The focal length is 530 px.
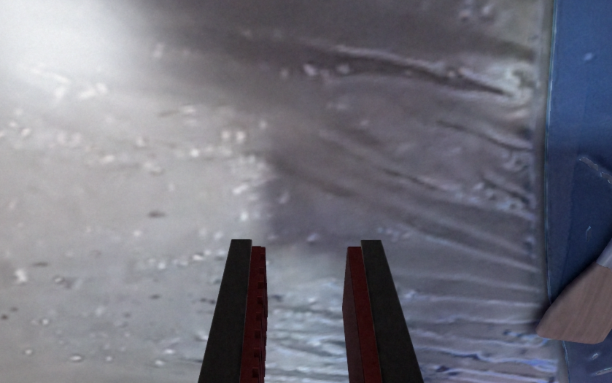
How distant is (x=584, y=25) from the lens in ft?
0.461

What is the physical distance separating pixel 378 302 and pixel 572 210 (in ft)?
0.316

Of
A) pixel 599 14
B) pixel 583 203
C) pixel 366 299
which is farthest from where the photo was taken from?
pixel 583 203

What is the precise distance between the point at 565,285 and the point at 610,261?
1.7 centimetres

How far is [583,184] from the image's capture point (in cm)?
16.4

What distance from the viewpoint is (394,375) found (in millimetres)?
90

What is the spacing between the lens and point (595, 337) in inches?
7.36

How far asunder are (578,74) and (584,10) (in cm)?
1.7

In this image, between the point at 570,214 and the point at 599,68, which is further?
the point at 570,214

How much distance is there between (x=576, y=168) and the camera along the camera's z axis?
161 mm

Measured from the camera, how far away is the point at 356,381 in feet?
0.330

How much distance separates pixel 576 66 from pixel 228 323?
11.6cm

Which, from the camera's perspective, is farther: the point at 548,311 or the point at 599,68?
the point at 548,311

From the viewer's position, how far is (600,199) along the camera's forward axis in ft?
0.547

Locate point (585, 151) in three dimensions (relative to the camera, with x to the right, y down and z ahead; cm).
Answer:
(8.2, -1.2, 15.8)

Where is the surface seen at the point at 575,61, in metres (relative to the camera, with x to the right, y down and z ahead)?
(0.073, -0.035, 0.145)

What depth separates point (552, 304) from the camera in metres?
0.182

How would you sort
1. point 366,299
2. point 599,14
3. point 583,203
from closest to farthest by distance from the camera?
point 366,299
point 599,14
point 583,203

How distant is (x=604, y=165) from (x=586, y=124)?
1.7 centimetres

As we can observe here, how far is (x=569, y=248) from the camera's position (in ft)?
0.572

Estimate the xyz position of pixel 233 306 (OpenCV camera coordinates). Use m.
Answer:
(-0.014, 0.022, 0.101)
